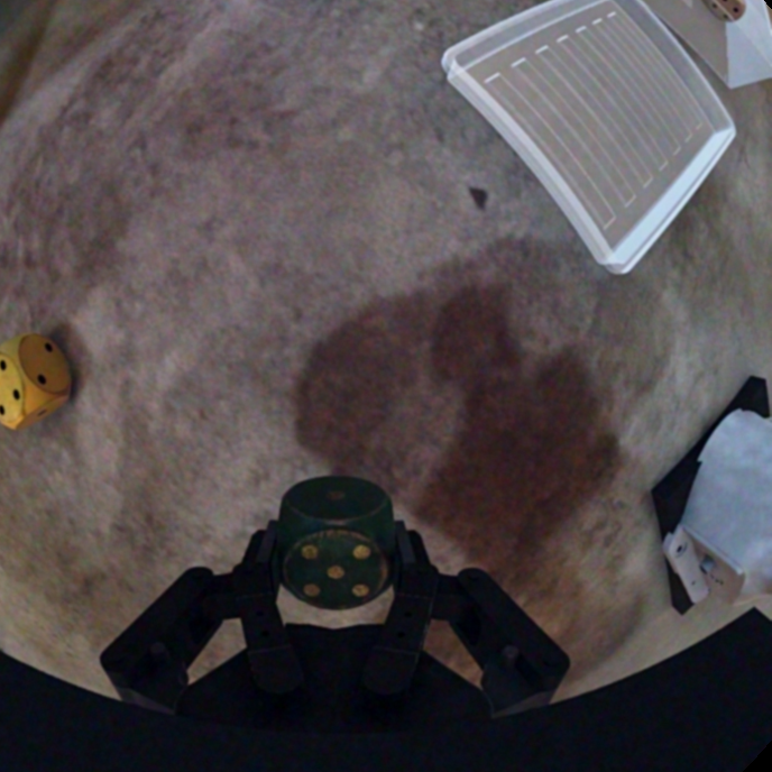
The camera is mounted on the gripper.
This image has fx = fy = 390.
wrist-cam end effector alignment to the yellow die near (24, 370)	Left 19 centimetres and up 8 centimetres
the shallow rectangular container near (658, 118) fingertip range	39 centimetres
the yellow die near (24, 370) camera depth	18 centimetres
